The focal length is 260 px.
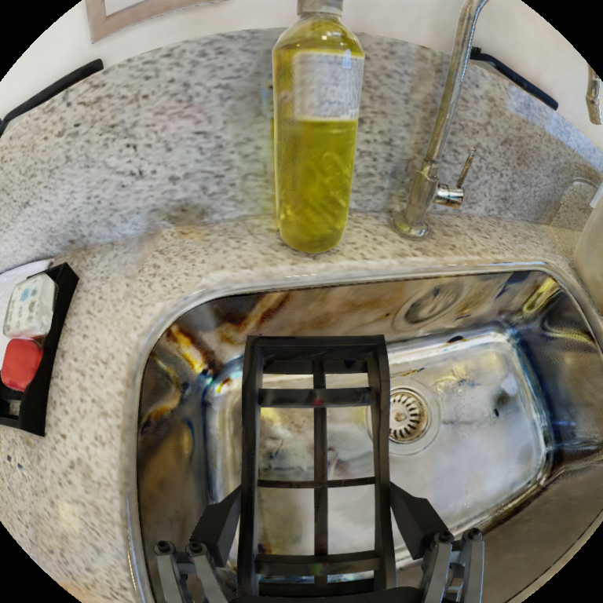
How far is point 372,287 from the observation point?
0.794 ft

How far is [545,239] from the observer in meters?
0.277

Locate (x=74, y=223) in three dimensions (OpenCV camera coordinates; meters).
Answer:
(-0.273, -0.094, 0.214)

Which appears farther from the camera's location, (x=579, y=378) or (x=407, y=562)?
(x=579, y=378)

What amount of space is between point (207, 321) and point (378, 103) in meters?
0.262

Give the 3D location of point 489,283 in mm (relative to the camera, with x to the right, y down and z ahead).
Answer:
(238, -23, 264)

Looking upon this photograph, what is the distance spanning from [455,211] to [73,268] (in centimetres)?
49.4

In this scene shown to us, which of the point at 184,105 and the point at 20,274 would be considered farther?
the point at 20,274

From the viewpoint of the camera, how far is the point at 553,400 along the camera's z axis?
0.864 ft

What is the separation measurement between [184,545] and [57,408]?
0.552 feet

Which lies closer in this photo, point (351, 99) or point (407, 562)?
point (351, 99)

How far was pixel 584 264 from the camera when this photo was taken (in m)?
0.211

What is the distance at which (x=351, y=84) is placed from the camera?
114 millimetres

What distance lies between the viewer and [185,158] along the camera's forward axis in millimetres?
196

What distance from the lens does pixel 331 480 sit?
0.417 ft

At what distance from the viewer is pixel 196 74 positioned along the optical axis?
135 millimetres

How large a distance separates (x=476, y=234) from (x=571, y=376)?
294 millimetres

